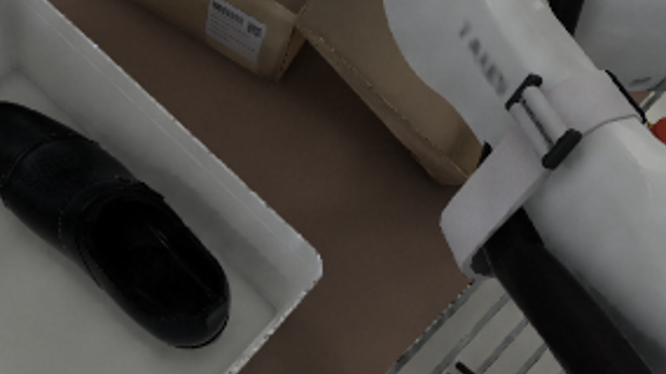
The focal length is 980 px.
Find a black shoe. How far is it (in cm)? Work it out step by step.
Pixel: (143, 251)
Opposite edges: (68, 259), (138, 179)
Apparent size = √((138 − 68)² + (259 − 179)²) = 106 px
True size ≈ 8.1 cm
Depth = focal length × true size / apparent size = 980 × 8.1 / 106 = 74.9 cm
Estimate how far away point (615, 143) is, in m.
0.297
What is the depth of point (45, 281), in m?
0.788
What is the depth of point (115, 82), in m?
0.742
